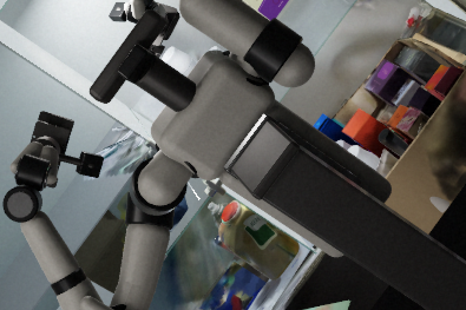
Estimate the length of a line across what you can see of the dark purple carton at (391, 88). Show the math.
Real size ≈ 7.6 cm
Edge pixels: (383, 100), (405, 70)
Size in the image = √((405 − 383)² + (100 − 70)²) = 37 px
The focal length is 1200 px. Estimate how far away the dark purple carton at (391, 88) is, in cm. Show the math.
Distance = focal length × real size ÷ size in the image = 1200 × 7.6 ÷ 37 = 246.5 cm
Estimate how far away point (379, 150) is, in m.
2.471
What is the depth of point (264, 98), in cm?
203.2
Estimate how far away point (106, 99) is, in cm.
202.6
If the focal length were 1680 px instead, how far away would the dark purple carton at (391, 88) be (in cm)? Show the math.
Distance = focal length × real size ÷ size in the image = 1680 × 7.6 ÷ 37 = 345.1 cm
